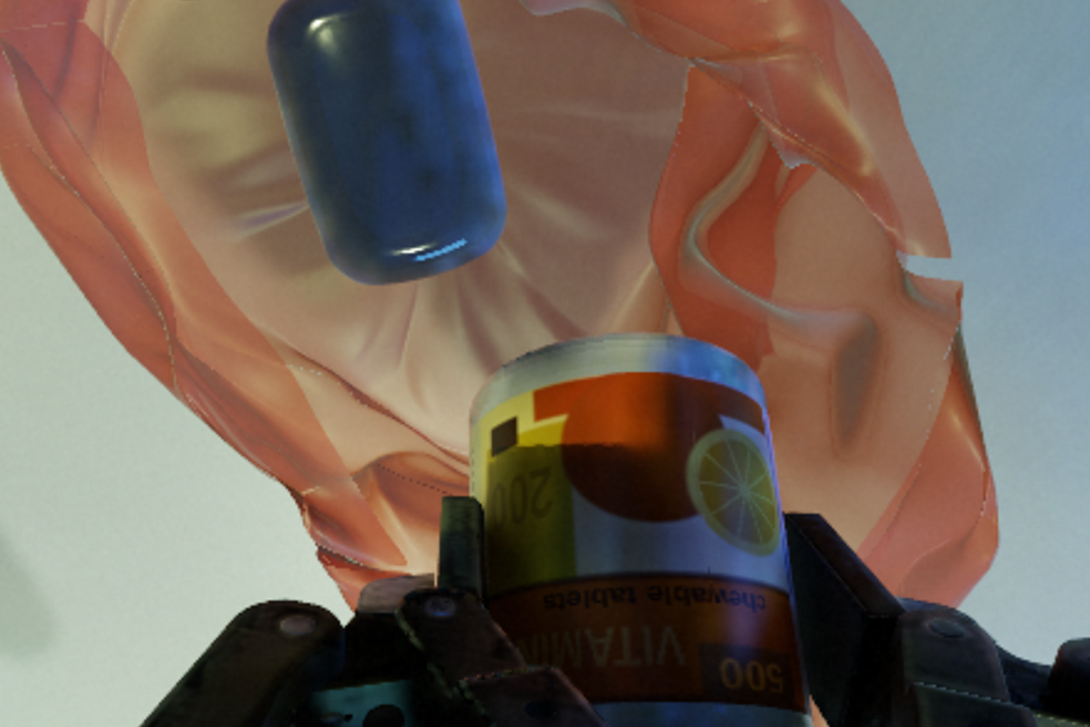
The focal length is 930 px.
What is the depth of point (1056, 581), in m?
0.336
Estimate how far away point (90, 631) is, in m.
0.322
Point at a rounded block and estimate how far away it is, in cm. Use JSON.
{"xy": [353, 63], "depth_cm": 18.3}
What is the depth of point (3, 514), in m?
0.308
